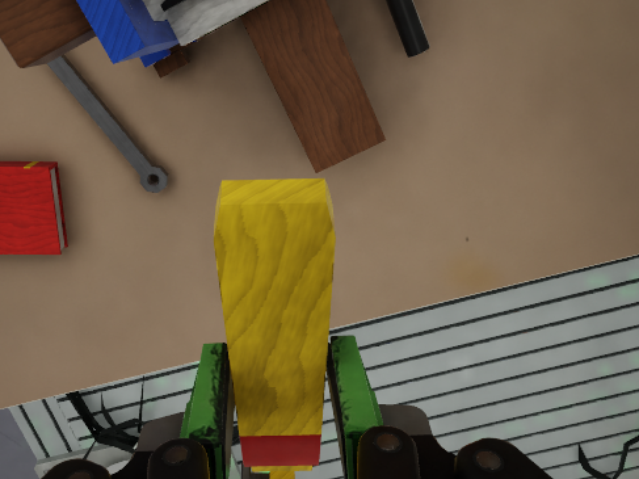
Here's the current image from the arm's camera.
Q1. i need the depth for the book at 29,214
Answer in centimetres.
A1. 41.3 centimetres.

Q2. Camera distance of the yellow tapered block at 289,365? Answer in centimetres.
A2. 14.0 centimetres.

Q3. how far away is pixel 59,252 from the camera in this shot
Answer in centimetres.
A3. 42.6 centimetres.

Q4. What's the 3D distance the yellow tapered block at 289,365 to the link at 144,164? Answer in centimetres.
A4. 31.5 centimetres.

Q5. Tell me the distance between the black rod at 416,37 and the book at 29,214. Answer in centimetres.
A5. 30.6 centimetres.

Q6. I wonder if pixel 528,278 is further away from the camera than the black rod at 416,37.
A6. Yes.

